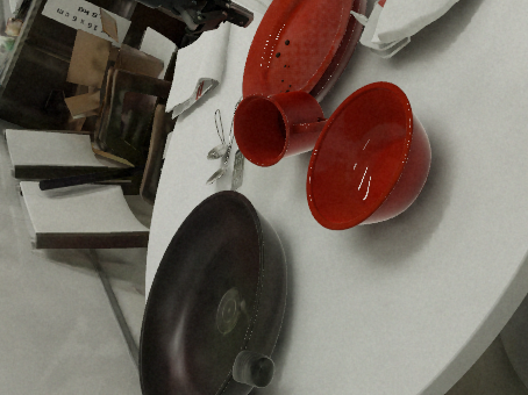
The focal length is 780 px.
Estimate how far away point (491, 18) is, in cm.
79.6
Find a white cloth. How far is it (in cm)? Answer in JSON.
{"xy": [390, 33], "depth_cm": 85.7}
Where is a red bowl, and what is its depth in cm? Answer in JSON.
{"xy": [383, 136], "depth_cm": 87.0}
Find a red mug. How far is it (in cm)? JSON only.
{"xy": [259, 143], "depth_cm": 100.7}
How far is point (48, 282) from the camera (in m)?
1.850
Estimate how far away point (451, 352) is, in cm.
69.3
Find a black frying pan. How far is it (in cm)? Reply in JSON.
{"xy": [241, 253], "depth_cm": 107.1}
